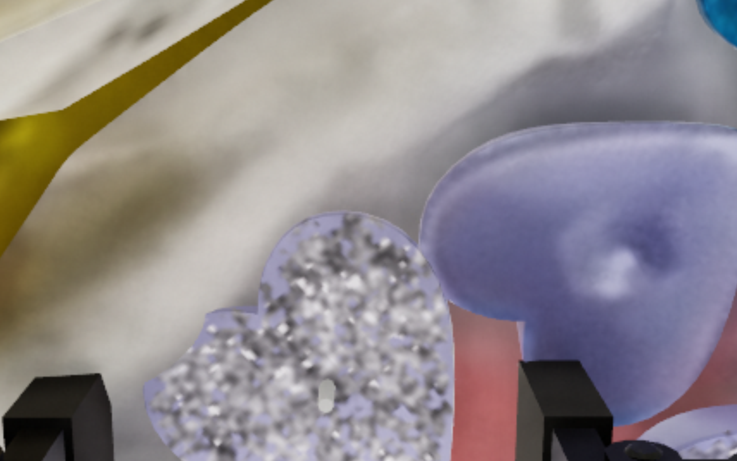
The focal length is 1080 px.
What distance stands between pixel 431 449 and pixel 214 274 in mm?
33

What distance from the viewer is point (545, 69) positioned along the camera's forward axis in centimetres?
12.1

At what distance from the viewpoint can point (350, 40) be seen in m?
0.11

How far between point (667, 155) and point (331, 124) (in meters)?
0.04

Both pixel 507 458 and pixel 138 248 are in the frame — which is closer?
pixel 138 248

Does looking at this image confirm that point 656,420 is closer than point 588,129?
No

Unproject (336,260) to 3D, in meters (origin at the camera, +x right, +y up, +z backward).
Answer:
(-0.004, -0.003, -0.121)

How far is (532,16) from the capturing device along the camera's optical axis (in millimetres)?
112

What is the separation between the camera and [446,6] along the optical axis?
0.11 meters

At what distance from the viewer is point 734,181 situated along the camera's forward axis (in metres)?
0.12

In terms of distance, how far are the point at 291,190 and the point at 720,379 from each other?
0.06m

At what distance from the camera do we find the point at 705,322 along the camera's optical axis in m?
0.12

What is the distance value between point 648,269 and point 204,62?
0.179 feet

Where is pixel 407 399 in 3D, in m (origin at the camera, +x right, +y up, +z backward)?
(0.004, -0.020, -0.125)

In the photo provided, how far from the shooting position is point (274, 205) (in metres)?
0.12

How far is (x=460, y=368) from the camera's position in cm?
13.7
